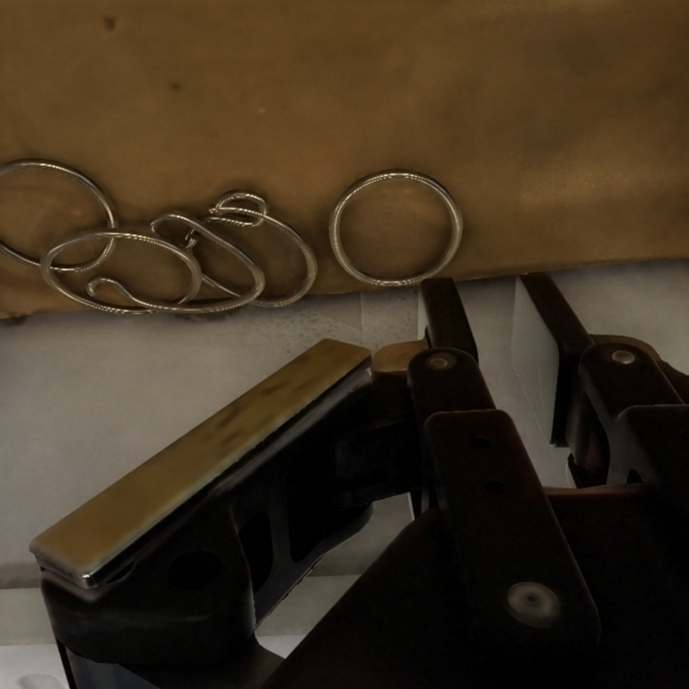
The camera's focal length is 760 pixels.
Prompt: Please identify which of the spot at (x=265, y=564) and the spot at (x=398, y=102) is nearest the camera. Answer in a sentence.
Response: Of the spot at (x=265, y=564) and the spot at (x=398, y=102), the lower depth value goes to the spot at (x=265, y=564).

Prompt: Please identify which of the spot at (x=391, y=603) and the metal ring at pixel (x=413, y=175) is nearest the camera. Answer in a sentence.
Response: Of the spot at (x=391, y=603) and the metal ring at pixel (x=413, y=175), the lower depth value goes to the spot at (x=391, y=603).

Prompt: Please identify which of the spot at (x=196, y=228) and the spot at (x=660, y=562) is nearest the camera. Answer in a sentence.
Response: Of the spot at (x=196, y=228) and the spot at (x=660, y=562), the lower depth value goes to the spot at (x=660, y=562).

